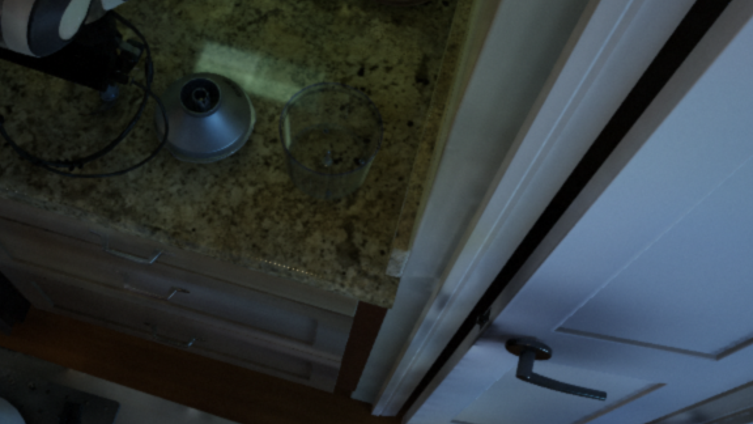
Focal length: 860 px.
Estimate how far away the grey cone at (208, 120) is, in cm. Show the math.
Real span: about 12.8 cm
Opposite edges: (205, 72), (212, 162)
Span in the image = sqrt((212 - 205)^2 + (162 - 72)^2) = 90 px
Depth = focal length * real span / span in the image = 860 * 12.8 / 90 = 122.3 cm
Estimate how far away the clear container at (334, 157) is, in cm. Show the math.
Real span: about 15.5 cm
Opposite edges: (302, 192), (350, 86)
Span in the image = sqrt((350 - 302)^2 + (192 - 86)^2) = 116 px
Depth = focal length * real span / span in the image = 860 * 15.5 / 116 = 114.9 cm
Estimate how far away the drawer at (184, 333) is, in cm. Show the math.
Real span: about 67.6 cm
Opposite edges: (13, 284), (337, 377)
Span in the image = sqrt((337 - 13)^2 + (377 - 284)^2) = 337 px
Depth = focal length * real span / span in the image = 860 * 67.6 / 337 = 172.5 cm
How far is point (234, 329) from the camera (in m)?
1.57
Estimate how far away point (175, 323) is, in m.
1.69
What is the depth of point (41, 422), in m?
1.08
